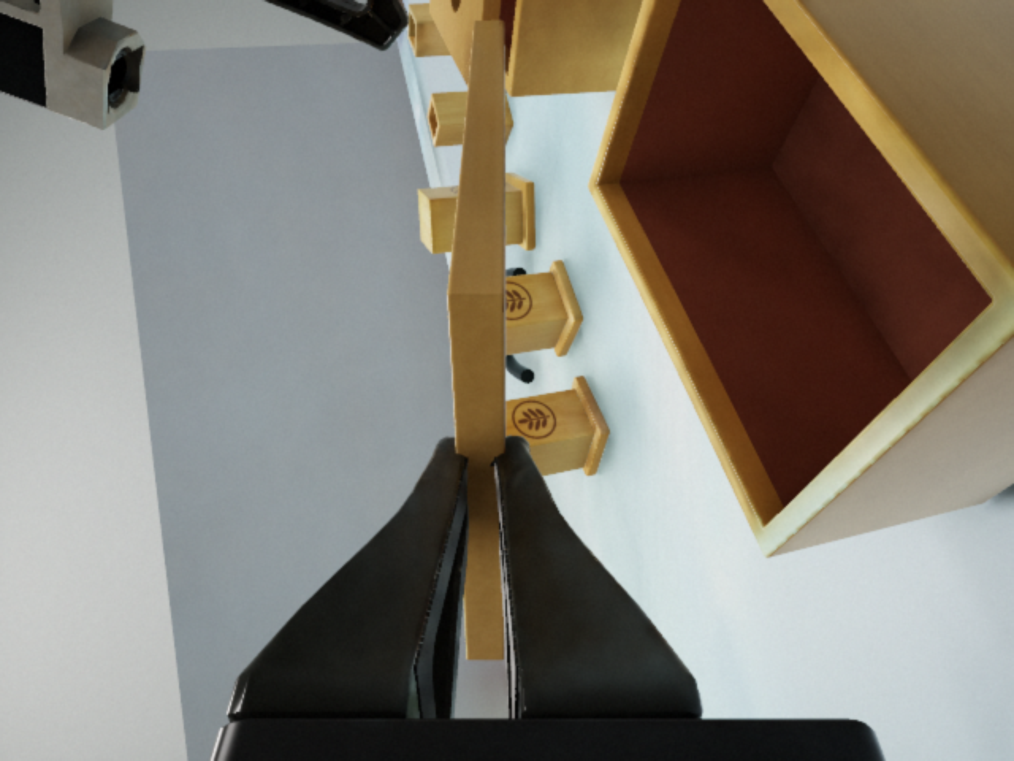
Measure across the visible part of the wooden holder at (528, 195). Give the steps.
True size ≈ 6.1 cm
Edges: (518, 174), (533, 250)
Size in pixels = √((533 − 518)² + (250 − 174)²) = 77 px
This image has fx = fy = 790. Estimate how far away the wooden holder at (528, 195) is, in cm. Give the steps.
Depth = focal length × true size ÷ size in pixels = 790 × 6.1 ÷ 77 = 62.6 cm
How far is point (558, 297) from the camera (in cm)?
57.5
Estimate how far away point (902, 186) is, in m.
0.27
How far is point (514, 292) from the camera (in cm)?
57.0
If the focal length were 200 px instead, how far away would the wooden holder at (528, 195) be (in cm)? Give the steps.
Depth = focal length × true size ÷ size in pixels = 200 × 6.1 ÷ 77 = 15.8 cm
